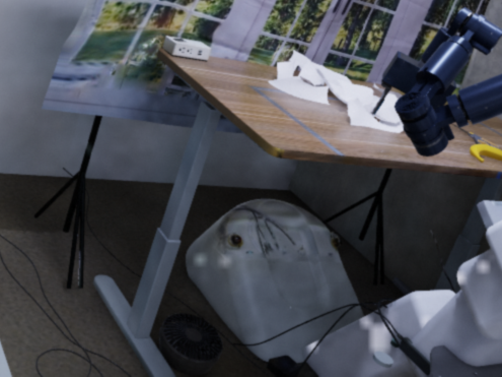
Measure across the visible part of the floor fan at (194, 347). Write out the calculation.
Physical size ≈ 20.2 cm
Edge pixels: (160, 330), (218, 359)
Size in pixels = √((218 - 160)² + (359 - 330)²) = 65 px
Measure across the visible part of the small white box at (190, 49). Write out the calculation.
Physical size ≈ 15.4 cm
Edge pixels: (163, 45), (209, 52)
Size in pixels = √((209 - 163)² + (52 - 45)²) = 47 px
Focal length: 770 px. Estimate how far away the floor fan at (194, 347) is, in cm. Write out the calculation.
Depth = focal length × physical size / size in pixels = 770 × 20.2 / 65 = 239.3 cm
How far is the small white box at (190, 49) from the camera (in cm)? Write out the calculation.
Depth = focal length × physical size / size in pixels = 770 × 15.4 / 47 = 252.3 cm
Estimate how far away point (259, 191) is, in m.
3.963
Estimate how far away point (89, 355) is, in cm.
233.4
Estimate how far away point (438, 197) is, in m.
3.285
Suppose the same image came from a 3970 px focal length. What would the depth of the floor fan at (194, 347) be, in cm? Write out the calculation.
Depth = focal length × physical size / size in pixels = 3970 × 20.2 / 65 = 1233.8 cm
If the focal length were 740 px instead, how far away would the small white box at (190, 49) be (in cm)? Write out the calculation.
Depth = focal length × physical size / size in pixels = 740 × 15.4 / 47 = 242.5 cm
